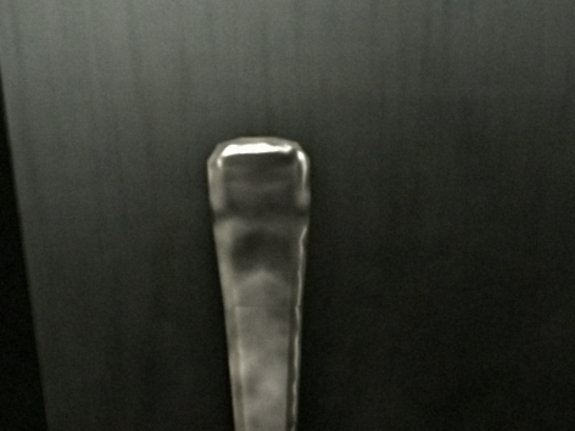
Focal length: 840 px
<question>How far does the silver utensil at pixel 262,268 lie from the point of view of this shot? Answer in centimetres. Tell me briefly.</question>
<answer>The silver utensil at pixel 262,268 is at a depth of 14.4 cm.</answer>
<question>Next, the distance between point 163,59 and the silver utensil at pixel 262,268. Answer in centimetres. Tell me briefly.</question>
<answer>The distance separating point 163,59 and the silver utensil at pixel 262,268 is roughly 3.9 cm.</answer>
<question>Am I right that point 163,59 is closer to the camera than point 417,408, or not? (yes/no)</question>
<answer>Yes.</answer>
